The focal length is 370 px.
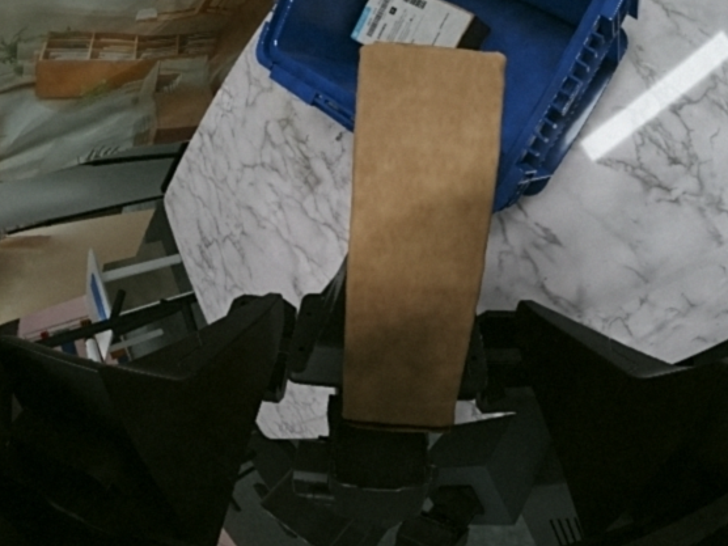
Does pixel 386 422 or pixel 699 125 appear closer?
pixel 386 422

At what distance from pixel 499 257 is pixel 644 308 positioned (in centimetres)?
16.6

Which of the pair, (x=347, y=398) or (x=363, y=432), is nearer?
(x=347, y=398)

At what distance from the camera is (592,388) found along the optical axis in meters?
0.07

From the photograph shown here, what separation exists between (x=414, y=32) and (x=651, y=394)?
365mm

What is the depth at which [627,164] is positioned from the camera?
0.27 metres

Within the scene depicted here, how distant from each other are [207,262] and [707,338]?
896 millimetres

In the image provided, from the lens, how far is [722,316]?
0.765ft

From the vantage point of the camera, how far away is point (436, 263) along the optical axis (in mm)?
83

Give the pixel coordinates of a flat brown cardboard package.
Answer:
(426, 235)

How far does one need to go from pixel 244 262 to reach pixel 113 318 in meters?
0.49

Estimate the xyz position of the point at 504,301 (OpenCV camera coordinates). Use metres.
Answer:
(0.154, 0.034, 0.384)

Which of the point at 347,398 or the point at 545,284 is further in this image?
the point at 545,284

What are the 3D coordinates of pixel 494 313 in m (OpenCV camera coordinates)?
(0.079, 0.026, 0.215)

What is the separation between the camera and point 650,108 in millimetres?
235

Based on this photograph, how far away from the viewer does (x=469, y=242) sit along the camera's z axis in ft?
0.27

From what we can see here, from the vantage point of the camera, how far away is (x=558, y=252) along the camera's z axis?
33.2cm

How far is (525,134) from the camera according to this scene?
201 mm
